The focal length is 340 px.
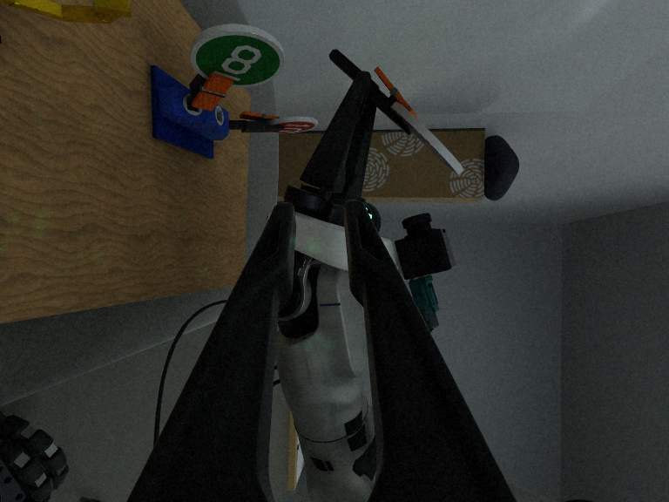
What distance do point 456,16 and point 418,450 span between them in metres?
0.878

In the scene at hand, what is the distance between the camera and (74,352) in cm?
27.4

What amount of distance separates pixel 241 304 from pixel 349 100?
195 millimetres

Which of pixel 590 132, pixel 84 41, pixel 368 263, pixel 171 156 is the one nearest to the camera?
pixel 368 263

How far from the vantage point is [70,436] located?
0.624 m

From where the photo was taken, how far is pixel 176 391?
37.72 inches

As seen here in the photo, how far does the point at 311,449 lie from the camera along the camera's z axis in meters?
0.280

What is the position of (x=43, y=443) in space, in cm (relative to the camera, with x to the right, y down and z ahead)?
(-36.0, 23.8, 42.5)

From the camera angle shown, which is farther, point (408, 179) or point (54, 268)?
point (408, 179)

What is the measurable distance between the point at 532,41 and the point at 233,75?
2.742ft

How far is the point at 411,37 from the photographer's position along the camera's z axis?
0.784 m

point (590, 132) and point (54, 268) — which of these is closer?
point (54, 268)

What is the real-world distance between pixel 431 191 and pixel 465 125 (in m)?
0.268

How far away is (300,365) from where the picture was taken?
25.0cm

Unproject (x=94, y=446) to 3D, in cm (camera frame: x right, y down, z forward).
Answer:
(-47.7, 38.8, 68.0)

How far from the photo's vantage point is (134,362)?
788 mm

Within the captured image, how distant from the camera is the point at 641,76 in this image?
3.009 feet
